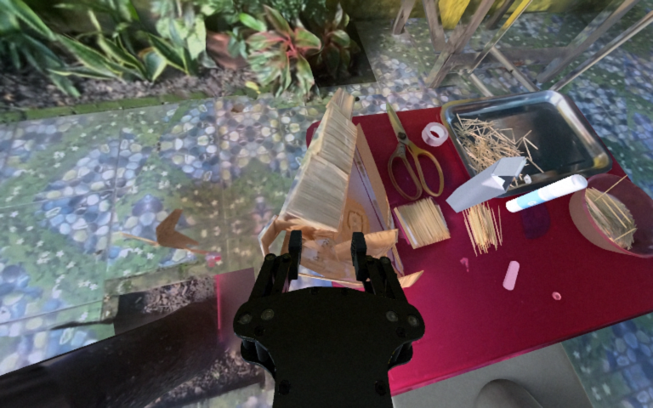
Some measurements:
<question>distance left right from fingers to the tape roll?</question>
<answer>It comes to 226 millimeters right.</answer>
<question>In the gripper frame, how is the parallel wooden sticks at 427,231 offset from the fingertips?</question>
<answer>Shift 160 millimeters right, 105 millimeters down and 142 millimeters forward.</answer>
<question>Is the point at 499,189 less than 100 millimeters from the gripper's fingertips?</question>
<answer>no</answer>
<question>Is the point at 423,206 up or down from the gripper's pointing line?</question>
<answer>To aim directly at the point at 423,206, the end effector must shift, in its own frame, down.</answer>
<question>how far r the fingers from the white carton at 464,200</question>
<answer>Something like 286 millimeters.</answer>
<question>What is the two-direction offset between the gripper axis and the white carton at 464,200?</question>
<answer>In the gripper's frame, pointing the fingers straight at the white carton at 464,200 calls for a shift of 221 millimeters right and 65 millimeters down.</answer>
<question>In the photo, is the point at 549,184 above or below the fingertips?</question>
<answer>The point at 549,184 appears above the fingertips in the photo.</answer>
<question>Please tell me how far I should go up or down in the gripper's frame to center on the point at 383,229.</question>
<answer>The TCP, moving up or down in the gripper frame to center on the point at 383,229, needs to go 104 millimeters down.</answer>
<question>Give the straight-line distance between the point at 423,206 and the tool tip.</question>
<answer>It measures 251 millimeters.</answer>
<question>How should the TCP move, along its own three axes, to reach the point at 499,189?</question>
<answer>The TCP reaches the point at 499,189 after a tool-frame translation of 235 millimeters right, 26 millimeters down and 132 millimeters forward.</answer>
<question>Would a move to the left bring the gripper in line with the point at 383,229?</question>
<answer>no</answer>
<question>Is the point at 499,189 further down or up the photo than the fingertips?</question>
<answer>In the photo, the point at 499,189 appears further up.</answer>
